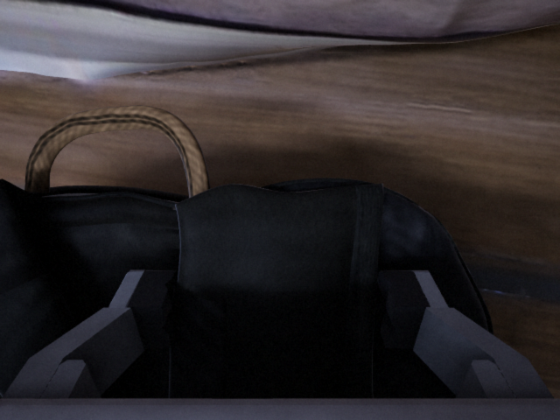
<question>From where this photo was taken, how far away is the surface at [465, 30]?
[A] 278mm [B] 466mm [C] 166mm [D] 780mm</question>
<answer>C</answer>
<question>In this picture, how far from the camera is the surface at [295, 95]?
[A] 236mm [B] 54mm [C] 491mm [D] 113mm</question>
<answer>A</answer>
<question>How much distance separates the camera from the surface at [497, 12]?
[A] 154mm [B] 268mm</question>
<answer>A</answer>
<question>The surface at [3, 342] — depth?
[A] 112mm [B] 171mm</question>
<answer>A</answer>
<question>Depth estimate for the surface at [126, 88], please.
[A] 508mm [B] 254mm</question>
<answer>B</answer>
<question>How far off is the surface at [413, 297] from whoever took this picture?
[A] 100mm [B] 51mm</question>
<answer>A</answer>
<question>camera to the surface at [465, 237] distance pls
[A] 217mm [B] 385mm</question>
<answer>A</answer>
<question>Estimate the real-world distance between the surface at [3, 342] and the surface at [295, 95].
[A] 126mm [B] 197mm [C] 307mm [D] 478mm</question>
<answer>B</answer>
